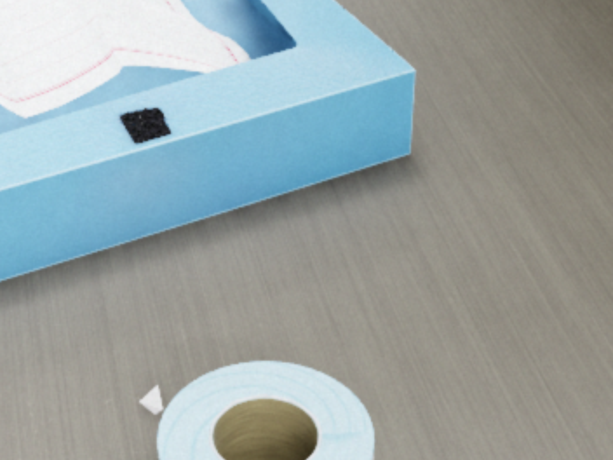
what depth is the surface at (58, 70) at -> 788 millimeters
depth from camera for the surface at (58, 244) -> 724 millimeters
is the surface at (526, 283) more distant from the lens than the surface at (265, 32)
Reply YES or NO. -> NO
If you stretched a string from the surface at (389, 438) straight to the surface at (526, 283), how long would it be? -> 135 millimeters
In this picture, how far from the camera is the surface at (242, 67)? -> 778 millimeters
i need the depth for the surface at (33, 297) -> 710 millimeters
